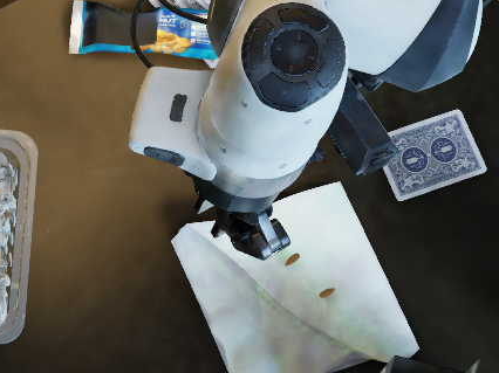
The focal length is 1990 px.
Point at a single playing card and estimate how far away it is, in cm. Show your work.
Position in the image: (430, 156)
Opposite edges: (384, 170), (474, 139)
Span in the image = sqrt((474 - 384)^2 + (170 - 139)^2) = 95 px
True span: about 8.8 cm
Depth = focal length * true span / span in the image = 1990 * 8.8 / 95 = 184.3 cm
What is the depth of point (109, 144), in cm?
174.1
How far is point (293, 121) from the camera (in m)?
1.302
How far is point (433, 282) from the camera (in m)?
1.725
